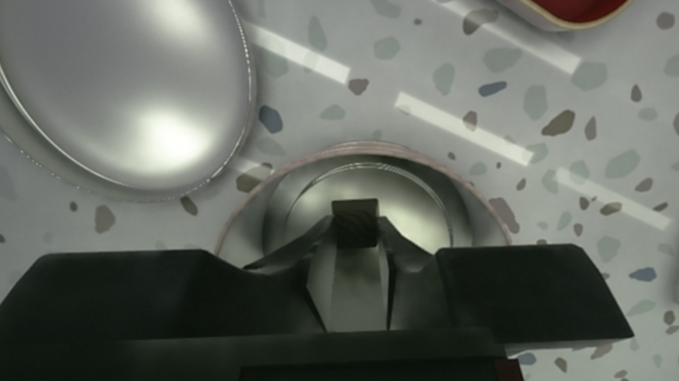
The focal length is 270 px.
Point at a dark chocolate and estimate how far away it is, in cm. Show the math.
Location: (350, 227)
Endpoints: (354, 199), (357, 248)
Apparent size = √((357 − 354)² + (248 − 199)²) = 49 px
Physical size ≈ 2.8 cm
Distance = focal length × physical size ÷ apparent size = 270 × 2.8 ÷ 49 = 15.4 cm
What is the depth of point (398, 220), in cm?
16.9
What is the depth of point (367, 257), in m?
0.177
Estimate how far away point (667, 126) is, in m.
0.161
